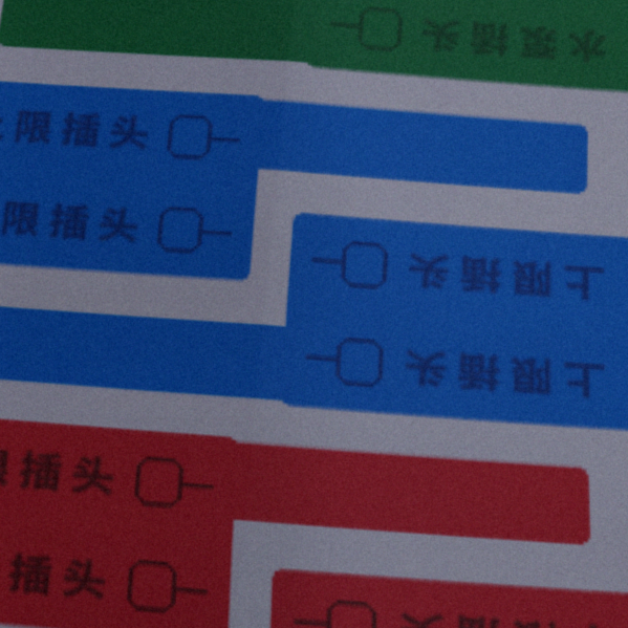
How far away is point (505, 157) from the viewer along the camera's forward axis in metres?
0.100

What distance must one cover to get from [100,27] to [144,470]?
44mm

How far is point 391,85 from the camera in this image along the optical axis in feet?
0.330

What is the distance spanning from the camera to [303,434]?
9.6 cm

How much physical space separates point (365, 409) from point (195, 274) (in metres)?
0.020

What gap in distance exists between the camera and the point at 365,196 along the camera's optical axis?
0.325 ft

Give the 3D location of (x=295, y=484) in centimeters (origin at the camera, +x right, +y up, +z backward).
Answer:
(-0.2, -1.5, -9.6)

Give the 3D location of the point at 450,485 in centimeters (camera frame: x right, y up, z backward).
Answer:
(1.2, -1.5, -9.6)

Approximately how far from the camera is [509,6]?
4.03 inches

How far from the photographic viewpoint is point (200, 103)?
10.0 cm

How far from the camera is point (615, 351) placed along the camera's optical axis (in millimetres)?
99

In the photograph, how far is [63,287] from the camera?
3.88 inches

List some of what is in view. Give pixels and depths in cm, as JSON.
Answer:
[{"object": "sticker sheet", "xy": [174, 79], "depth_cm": 10.1}]

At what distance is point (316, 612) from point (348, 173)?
40 millimetres

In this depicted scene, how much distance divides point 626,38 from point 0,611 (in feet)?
0.263
